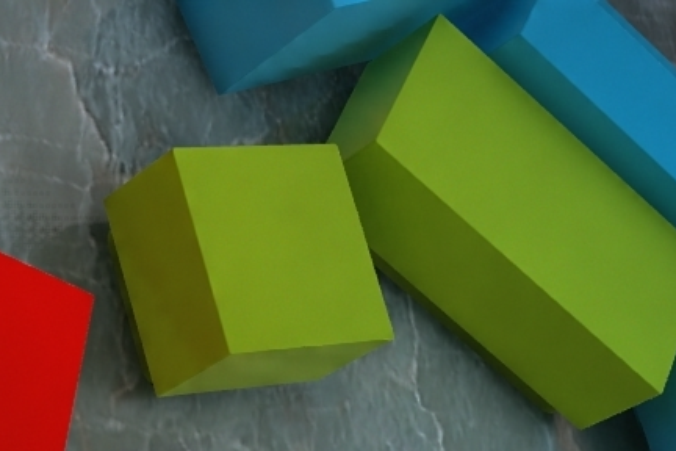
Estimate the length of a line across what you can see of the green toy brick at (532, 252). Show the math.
Real span ~ 6.9 cm
Edges: (353, 89), (668, 377)
Span in the image = sqrt((668 - 353)**2 + (377 - 89)**2) = 427 px
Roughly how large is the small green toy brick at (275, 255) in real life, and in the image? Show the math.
Real span ~ 3.7 cm
Edges: (122, 297), (362, 232)
Span in the image = sqrt((362 - 122)**2 + (297 - 232)**2) = 249 px
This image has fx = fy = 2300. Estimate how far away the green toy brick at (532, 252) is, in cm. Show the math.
Depth = focal length * real span / span in the image = 2300 * 6.9 / 427 = 37.2 cm
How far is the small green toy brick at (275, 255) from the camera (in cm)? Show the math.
Depth = focal length * real span / span in the image = 2300 * 3.7 / 249 = 34.2 cm
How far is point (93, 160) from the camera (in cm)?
35.1
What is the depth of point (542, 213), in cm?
36.7
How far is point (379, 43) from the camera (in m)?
0.382
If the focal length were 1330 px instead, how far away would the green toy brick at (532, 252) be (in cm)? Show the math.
Depth = focal length * real span / span in the image = 1330 * 6.9 / 427 = 21.5 cm
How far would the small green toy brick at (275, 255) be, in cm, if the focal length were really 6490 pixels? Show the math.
Depth = focal length * real span / span in the image = 6490 * 3.7 / 249 = 96.4 cm
